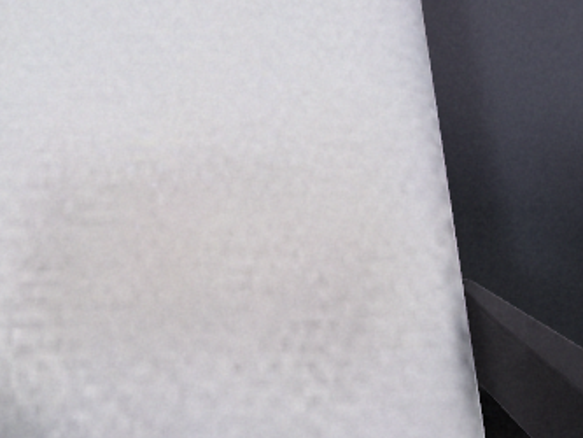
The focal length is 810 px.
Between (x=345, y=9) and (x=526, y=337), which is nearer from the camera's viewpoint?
(x=526, y=337)

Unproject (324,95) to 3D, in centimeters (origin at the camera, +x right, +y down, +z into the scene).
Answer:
(0.5, -1.7, 11.2)

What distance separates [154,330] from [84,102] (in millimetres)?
32

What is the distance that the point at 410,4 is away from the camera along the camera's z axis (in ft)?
0.39

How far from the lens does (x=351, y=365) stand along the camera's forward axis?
0.336 feet

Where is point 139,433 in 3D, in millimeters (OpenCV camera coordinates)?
(-18, 25, 97)

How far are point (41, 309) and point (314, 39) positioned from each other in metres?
0.05

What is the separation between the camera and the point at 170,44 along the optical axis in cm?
11.1

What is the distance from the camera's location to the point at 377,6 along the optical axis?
11.7 cm

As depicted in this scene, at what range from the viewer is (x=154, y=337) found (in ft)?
0.33

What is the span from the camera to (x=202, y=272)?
10.3 centimetres

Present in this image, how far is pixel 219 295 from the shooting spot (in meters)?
0.10

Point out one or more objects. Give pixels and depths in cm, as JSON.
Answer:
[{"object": "white power bank", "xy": [286, 291], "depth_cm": 10.4}]

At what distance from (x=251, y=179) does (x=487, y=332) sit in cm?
3.4

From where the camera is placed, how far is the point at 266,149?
10.9 centimetres

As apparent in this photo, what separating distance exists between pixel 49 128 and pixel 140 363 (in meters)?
0.03
